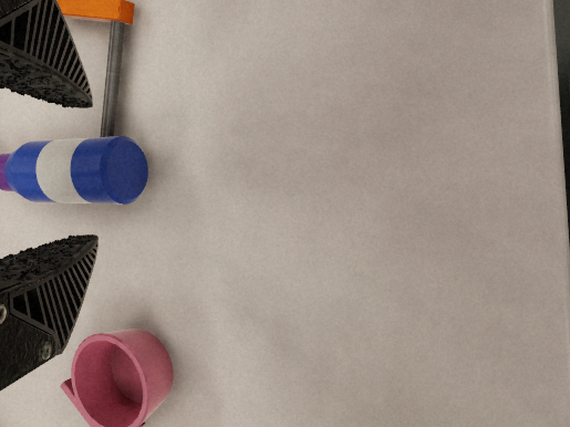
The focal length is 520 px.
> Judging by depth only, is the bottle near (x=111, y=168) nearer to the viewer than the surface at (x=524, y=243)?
no
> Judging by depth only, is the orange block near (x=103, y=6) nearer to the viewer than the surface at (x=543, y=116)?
no
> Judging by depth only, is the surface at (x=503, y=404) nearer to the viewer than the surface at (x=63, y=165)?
yes
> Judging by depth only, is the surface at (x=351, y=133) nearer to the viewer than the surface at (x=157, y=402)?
yes
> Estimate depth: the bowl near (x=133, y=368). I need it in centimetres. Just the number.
23.1
